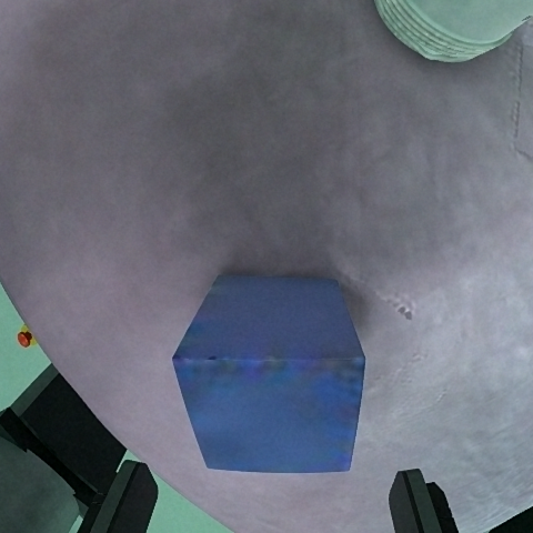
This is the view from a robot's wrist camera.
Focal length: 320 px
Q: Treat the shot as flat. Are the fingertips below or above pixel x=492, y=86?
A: below
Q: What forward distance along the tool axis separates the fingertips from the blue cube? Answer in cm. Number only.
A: 2.4
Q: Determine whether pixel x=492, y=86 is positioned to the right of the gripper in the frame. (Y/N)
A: Y
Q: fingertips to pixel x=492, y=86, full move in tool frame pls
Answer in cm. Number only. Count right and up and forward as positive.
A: (12.2, 15.3, 9.8)
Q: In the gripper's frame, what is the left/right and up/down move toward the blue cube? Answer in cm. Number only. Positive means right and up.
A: (0.1, 3.8)
